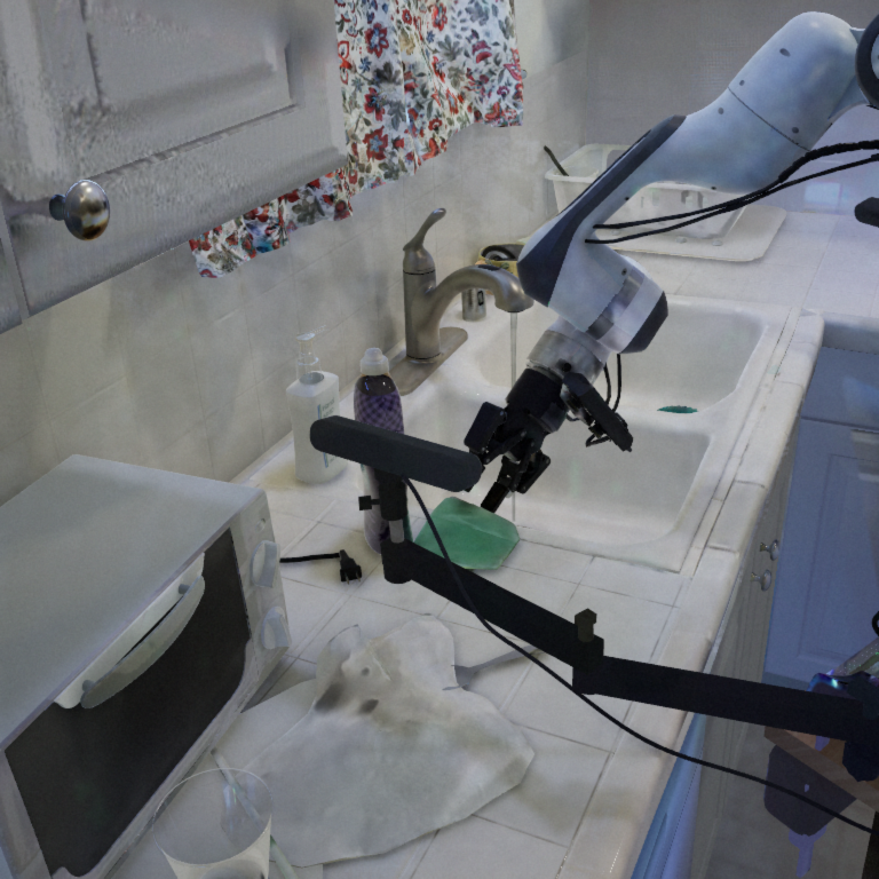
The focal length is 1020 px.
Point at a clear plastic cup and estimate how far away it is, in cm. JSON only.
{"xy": [236, 805], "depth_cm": 78.2}
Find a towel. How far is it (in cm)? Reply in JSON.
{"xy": [396, 760], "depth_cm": 89.6}
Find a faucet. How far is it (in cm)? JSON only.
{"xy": [420, 308], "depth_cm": 157.9}
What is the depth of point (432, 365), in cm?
162.2
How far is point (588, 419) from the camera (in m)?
1.255
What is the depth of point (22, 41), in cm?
54.5
